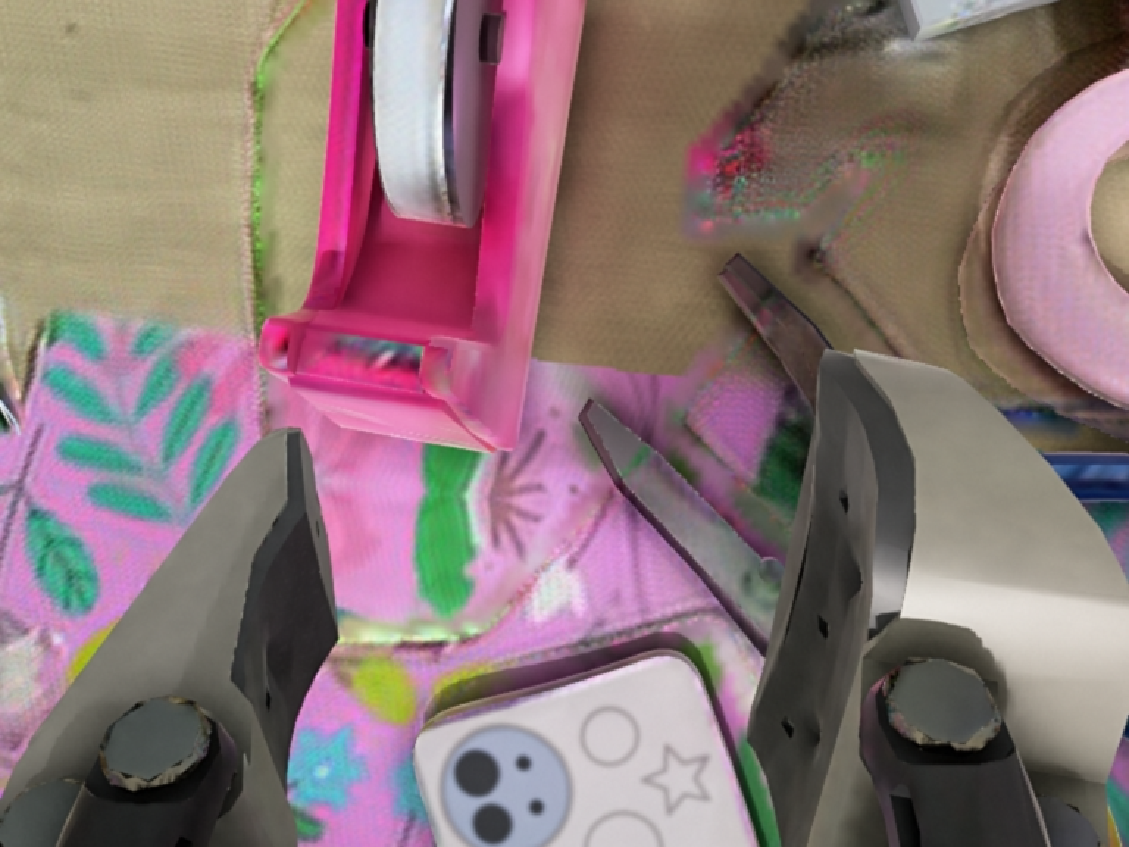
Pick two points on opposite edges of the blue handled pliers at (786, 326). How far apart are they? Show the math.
Physical size ≈ 1.2 cm
Opposite edges: (765, 341), (804, 314)
Size in pixels = √((804 − 765)² + (341 − 314)²) = 47 px
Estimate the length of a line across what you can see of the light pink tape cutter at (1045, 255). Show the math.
Physical size ≈ 3.6 cm
Opposite edges: (963, 255), (1099, 255)
Size in pixels = 1099 − 963 = 136 px
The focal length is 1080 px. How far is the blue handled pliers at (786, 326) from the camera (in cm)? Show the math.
Distance from the camera = focal length × physical size ÷ size in pixels = 1080 × 1.2 ÷ 47 = 27.6 cm
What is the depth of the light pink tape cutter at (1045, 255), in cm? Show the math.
Distance from the camera = focal length × physical size ÷ size in pixels = 1080 × 3.6 ÷ 136 = 28.6 cm
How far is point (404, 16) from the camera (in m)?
0.200
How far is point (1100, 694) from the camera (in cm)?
8.1
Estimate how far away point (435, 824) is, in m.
0.290
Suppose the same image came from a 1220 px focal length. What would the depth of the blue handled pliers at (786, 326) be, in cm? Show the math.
Distance from the camera = focal length × physical size ÷ size in pixels = 1220 × 1.2 ÷ 47 = 31.1 cm
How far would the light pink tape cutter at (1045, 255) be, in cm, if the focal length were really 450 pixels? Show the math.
Distance from the camera = focal length × physical size ÷ size in pixels = 450 × 3.6 ÷ 136 = 11.9 cm
